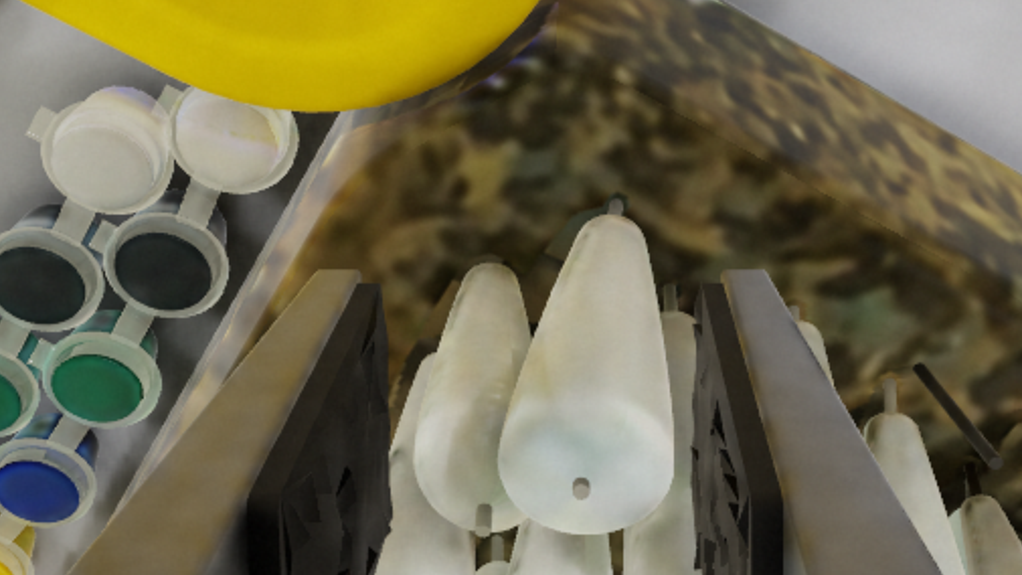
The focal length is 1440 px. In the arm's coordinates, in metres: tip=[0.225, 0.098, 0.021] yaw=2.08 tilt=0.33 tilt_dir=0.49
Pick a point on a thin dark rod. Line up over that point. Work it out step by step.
Thin dark rod: at (972, 430)
Where the gripper would land: (558, 106)
Error right in the picture ~ 0.051 m
Error up in the picture ~ -0.033 m
Picture right, in the arm's axes = (cos(yaw), sin(yaw)) = (cos(2.08), sin(2.08)) = (-0.487, 0.873)
Picture up, in the arm's axes = (-sin(yaw), cos(yaw)) = (-0.873, -0.487)
Move = error right * picture right + error up * picture up = 0.051 * (-0.487, 0.873) + (-0.033) * (-0.873, -0.487) = (0.004, 0.061) m
Target = tip + move = (0.225, 0.098) + (0.004, 0.061) = (0.229, 0.159) m
Length of the move = sqrt(0.004**2 + 0.061**2) = 0.061 m
Lined up already (within 0.02 m)? 0.061 >= 0.02, so no
